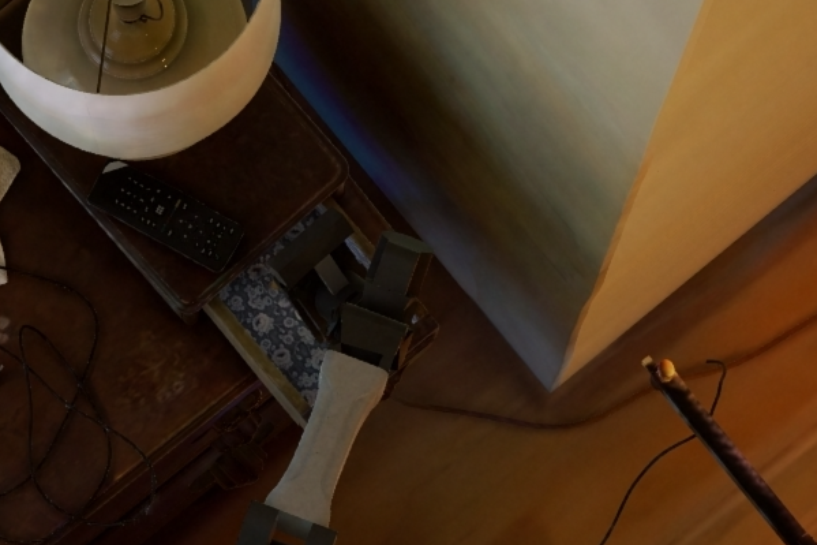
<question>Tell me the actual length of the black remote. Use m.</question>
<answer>0.16 meters</answer>
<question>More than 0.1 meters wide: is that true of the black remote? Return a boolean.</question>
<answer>false</answer>
